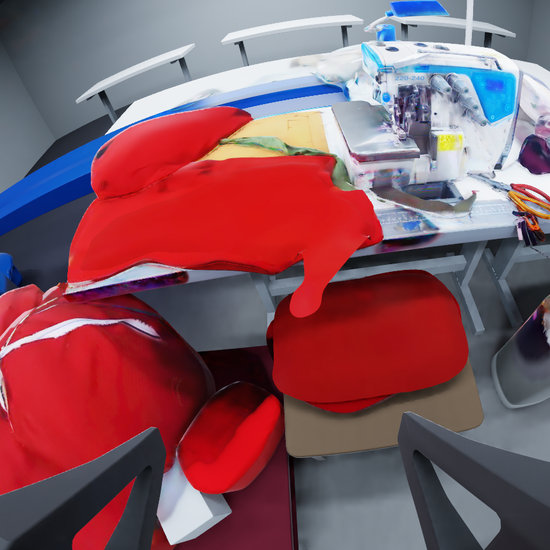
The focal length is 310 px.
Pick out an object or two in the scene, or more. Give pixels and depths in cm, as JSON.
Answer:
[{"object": "overlock machine cloth plate", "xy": [357, 120], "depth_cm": 50.7}]

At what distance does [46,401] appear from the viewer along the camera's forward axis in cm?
42.8

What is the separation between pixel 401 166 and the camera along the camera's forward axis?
1.547 feet

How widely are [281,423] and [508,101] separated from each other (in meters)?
0.78

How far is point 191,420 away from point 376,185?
61.4 centimetres

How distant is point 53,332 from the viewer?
464 millimetres

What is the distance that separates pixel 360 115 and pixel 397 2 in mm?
257

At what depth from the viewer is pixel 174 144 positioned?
0.67 meters

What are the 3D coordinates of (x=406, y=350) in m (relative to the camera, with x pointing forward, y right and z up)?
(0.507, 0.234, -0.133)

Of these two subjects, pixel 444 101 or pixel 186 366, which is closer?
pixel 444 101

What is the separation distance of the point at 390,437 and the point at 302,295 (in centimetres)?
32.9

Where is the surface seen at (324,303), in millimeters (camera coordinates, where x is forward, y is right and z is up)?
(601, 98, -57)

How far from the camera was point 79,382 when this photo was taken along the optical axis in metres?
0.46

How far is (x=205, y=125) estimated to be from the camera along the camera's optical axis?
71.1 cm

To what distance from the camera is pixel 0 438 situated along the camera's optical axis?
0.37m

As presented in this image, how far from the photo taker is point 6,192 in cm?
103.4

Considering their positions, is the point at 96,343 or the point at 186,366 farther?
the point at 186,366

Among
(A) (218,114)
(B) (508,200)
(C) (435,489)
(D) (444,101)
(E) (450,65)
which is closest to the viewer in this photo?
(C) (435,489)
